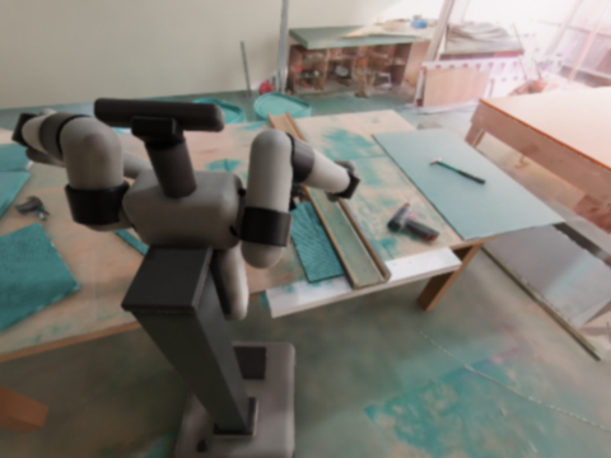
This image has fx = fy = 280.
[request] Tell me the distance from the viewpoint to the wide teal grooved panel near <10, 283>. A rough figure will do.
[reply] 0.87 m.
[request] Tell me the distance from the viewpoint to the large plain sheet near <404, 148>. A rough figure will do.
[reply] 1.63 m.
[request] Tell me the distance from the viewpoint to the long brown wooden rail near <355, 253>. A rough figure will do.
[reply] 1.04 m.
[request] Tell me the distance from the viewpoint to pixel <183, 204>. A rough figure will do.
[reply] 0.48 m.
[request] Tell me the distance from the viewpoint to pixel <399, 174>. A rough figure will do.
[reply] 1.46 m.
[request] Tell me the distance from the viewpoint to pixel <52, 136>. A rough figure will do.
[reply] 0.44 m.
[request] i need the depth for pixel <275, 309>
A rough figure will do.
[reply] 0.88 m.
